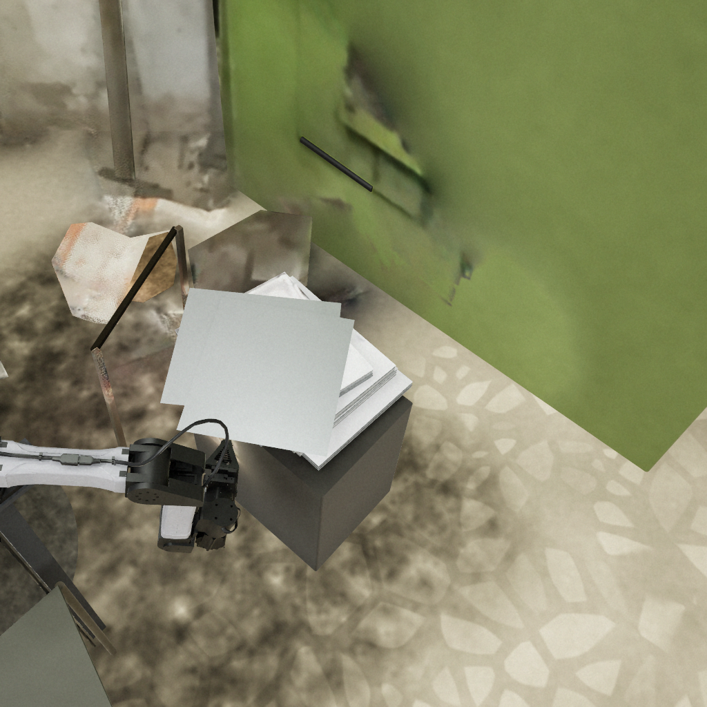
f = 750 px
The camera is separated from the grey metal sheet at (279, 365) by 5.6 feet.
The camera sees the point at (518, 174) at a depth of 6.3 feet.
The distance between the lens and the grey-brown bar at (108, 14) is 8.5 feet.
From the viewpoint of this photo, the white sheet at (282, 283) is 6.0 feet away.
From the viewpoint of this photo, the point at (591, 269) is 6.4 feet away.
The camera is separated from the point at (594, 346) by 7.0 feet.
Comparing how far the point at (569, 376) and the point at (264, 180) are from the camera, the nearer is the point at (569, 376).
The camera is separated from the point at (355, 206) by 8.1 feet.
